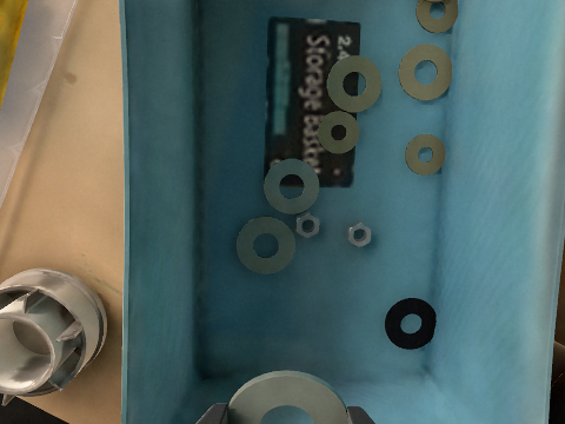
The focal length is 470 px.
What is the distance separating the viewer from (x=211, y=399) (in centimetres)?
20.3

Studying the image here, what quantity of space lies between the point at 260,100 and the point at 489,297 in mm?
117

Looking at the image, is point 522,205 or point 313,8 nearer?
point 522,205

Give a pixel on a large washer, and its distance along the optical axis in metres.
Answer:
(294, 382), 0.093 metres

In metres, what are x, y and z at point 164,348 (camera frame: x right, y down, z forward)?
(-0.041, 0.047, 0.165)

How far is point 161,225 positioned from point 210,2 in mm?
95

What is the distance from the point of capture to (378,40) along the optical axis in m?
0.19

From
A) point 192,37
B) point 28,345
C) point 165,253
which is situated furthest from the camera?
point 28,345

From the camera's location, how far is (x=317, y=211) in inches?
8.03

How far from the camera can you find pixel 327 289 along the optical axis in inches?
8.27

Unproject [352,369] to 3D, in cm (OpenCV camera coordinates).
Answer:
(3.2, 7.2, 21.6)

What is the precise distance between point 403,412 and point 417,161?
10.5 cm

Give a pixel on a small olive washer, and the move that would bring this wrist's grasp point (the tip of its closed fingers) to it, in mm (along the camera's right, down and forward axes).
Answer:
(345, 143), offset (26, -75, 98)

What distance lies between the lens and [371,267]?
209mm

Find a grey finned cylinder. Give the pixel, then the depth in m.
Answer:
[25,330], 0.210 m

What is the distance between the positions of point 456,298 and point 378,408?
0.185 feet

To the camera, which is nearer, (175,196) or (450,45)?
(175,196)

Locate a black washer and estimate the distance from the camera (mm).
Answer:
(399, 307), 210 mm

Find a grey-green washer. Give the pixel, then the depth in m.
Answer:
(301,167), 0.199 m

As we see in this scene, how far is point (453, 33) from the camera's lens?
19.2 cm

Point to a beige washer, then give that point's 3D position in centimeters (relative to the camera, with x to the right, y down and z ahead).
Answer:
(372, 84), at (3.7, -5.3, 19.4)

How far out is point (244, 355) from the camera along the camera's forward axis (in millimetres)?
214

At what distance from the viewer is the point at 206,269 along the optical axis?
0.680 feet
